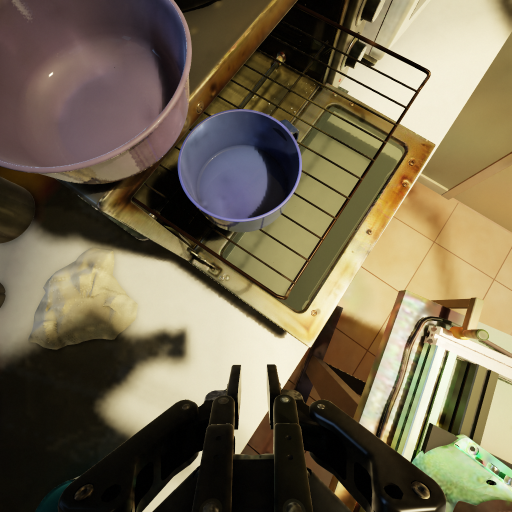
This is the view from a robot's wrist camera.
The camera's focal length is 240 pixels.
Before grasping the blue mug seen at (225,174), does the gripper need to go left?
yes
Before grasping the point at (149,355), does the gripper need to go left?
yes
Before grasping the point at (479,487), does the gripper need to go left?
no
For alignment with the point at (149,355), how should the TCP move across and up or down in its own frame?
16.2 cm to the left; 7.5 cm down
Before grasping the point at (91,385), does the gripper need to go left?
yes
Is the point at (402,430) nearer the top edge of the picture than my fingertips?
no
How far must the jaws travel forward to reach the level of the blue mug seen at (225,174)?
9.0 cm
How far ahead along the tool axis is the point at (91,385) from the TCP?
17.9 cm
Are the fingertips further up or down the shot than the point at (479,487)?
up
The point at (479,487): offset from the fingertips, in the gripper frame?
32.2 cm to the right; 25.4 cm down; 15.4 cm forward
